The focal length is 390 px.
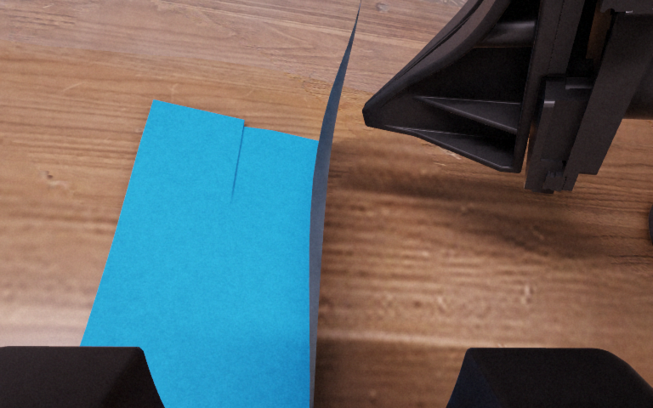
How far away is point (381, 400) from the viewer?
24.3 cm

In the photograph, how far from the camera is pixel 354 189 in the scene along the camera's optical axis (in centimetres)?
30.6

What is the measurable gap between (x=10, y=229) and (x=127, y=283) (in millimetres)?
80

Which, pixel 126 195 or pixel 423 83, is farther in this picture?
pixel 126 195

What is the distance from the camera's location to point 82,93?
29.6cm

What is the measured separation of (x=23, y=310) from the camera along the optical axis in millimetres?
227

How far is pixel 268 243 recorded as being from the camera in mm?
271

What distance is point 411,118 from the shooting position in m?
0.193

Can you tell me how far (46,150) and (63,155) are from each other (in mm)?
12

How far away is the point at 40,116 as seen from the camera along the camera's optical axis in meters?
0.281

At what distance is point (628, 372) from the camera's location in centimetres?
4.6

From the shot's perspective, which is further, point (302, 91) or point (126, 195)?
point (302, 91)

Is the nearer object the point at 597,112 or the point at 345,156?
the point at 597,112

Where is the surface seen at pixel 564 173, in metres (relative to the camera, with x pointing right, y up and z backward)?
(0.089, 0.011, -0.146)

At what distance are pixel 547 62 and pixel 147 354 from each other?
0.242 metres

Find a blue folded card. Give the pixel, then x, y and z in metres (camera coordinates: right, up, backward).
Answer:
[251, 328], at (-0.047, -0.078, -0.245)

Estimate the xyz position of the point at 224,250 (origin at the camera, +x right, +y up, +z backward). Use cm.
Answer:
(-6.8, -3.1, -26.3)

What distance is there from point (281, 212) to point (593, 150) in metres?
0.195
